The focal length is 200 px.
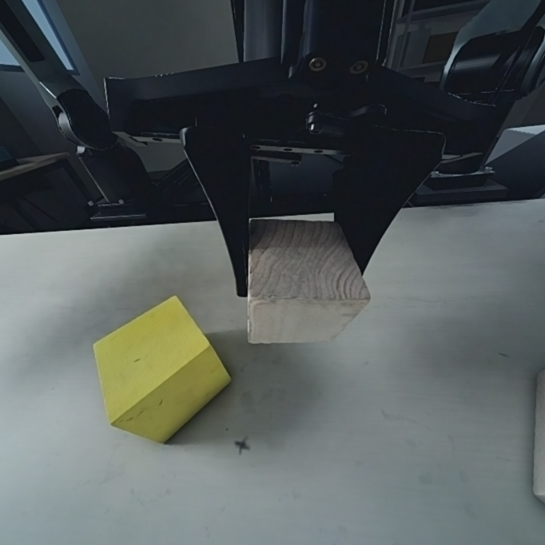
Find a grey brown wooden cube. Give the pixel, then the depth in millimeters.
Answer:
[294, 305], 83 millimeters

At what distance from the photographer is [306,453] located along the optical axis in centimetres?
13.5

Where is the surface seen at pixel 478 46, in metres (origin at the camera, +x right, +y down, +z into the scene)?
(0.250, -0.278, 0.245)

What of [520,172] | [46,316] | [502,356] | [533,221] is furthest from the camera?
[520,172]

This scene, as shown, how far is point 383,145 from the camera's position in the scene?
7.7cm

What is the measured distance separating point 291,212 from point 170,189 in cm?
32.0

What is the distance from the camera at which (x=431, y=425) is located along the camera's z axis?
0.142 metres

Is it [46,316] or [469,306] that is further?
[46,316]

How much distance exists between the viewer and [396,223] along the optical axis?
316 mm

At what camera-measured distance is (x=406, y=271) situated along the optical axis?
9.55 inches

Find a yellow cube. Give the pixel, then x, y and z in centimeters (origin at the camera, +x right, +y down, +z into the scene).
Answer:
[137,367], at (-8.2, 5.7, 12.0)

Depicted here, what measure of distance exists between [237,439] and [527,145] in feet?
3.336

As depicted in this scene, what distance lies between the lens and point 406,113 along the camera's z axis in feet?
0.264

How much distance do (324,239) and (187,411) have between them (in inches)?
5.93

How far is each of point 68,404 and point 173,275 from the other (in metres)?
0.153

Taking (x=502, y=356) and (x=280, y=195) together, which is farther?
(x=280, y=195)

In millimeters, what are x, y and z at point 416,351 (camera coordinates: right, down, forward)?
(118, 64, 177)

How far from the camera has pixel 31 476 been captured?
0.134 meters

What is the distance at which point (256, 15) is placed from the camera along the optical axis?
66 mm
